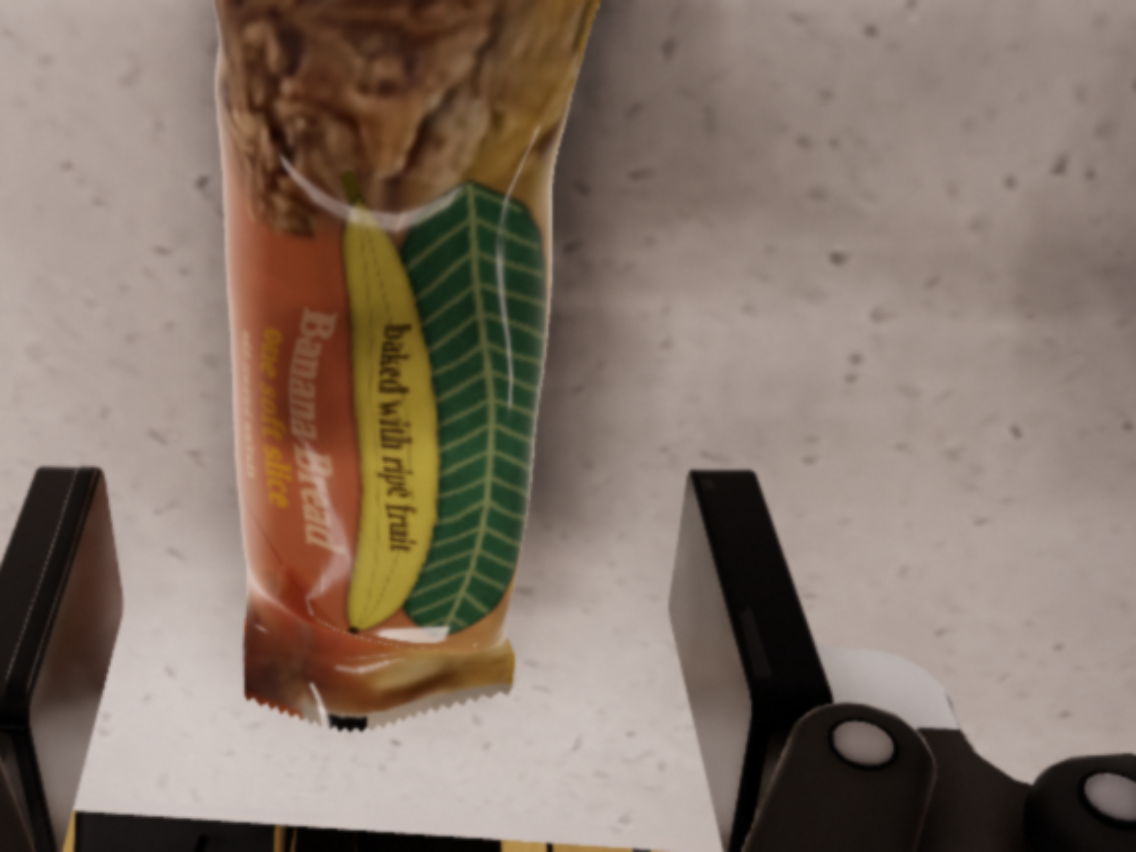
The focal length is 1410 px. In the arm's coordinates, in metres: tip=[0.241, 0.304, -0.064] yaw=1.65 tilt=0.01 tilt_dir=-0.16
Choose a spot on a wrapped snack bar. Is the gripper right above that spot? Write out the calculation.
Wrapped snack bar: at (426, 231)
Spot straight below the gripper: (399, 425)
Error right in the image: about 0.003 m
Error up in the image: about 0.028 m
Image right, in the arm's axes = (cos(yaw), sin(yaw)) = (cos(1.65), sin(1.65)) = (-0.079, 0.997)
Image up, in the arm's axes = (-sin(yaw), cos(yaw)) = (-0.997, -0.079)
Move = error right * image right + error up * image up = 0.003 * (-0.079, 0.997) + 0.028 * (-0.997, -0.079) = (-0.028, 0.001) m
Target = tip + move = (0.241, 0.304) + (-0.028, 0.001) = (0.213, 0.305) m
Length of the move = sqrt((-0.028)^2 + 0.001^2) = 0.028 m
Lined up (within 0.02 m)? 0.028 >= 0.02, so no
